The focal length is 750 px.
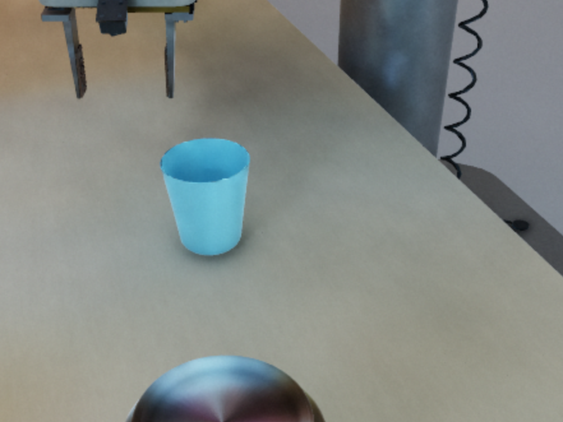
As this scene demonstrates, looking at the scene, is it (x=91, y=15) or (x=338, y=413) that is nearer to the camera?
(x=338, y=413)

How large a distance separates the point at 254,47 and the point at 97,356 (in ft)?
1.995

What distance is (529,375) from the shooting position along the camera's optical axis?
0.536 metres

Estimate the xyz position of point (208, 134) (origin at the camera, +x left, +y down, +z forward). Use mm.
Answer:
(82, -85, 843)

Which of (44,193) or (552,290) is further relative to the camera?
(44,193)

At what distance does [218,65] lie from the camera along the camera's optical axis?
1.002 meters

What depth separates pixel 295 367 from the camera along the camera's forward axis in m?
0.541

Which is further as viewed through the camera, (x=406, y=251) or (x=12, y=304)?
(x=406, y=251)

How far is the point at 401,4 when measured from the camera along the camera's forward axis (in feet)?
3.248

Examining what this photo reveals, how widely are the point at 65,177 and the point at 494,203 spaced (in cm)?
88.5

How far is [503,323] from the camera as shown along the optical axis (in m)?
0.581

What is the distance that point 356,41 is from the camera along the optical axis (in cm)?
104.3

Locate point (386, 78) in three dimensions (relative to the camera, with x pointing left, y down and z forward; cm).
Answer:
(-13.9, -17.8, 104.7)

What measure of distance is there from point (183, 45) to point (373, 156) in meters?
0.397

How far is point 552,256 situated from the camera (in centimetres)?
127.5

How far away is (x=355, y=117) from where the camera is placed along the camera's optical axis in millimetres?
869

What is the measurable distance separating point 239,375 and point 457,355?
0.252 m
